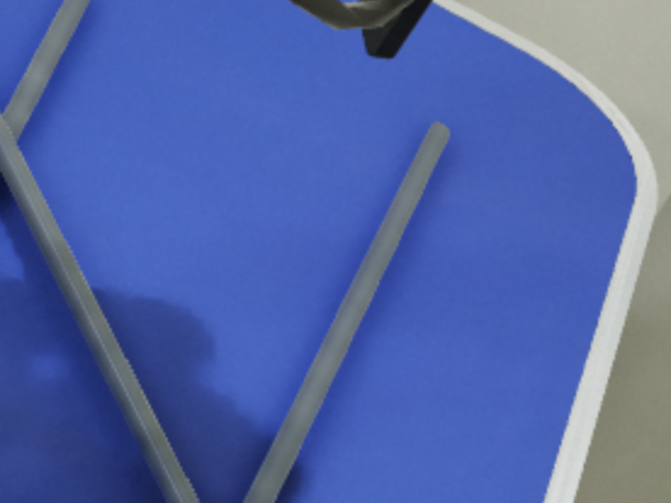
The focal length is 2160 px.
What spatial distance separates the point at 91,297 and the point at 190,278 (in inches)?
2.40

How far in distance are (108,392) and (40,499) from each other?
0.176 feet

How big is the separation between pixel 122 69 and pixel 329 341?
0.479 feet

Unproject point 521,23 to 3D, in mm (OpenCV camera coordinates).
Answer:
(95, -117, 1108)

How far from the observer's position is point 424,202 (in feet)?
2.639

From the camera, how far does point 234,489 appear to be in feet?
2.150

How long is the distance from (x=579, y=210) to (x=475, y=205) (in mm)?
50

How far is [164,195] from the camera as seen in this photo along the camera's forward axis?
74.5 cm

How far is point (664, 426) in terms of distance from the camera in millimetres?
1245

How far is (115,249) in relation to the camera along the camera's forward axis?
714mm

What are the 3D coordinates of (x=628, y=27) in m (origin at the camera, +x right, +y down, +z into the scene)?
(0.148, -0.113, 1.098)

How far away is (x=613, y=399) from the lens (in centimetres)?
124.1

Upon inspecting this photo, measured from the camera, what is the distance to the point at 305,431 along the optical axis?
673 millimetres

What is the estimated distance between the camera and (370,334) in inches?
28.97

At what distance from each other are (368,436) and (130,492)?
0.094 metres

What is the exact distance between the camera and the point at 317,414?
0.695 m

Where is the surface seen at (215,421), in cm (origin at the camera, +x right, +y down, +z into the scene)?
(-3.8, 5.3, 67.4)
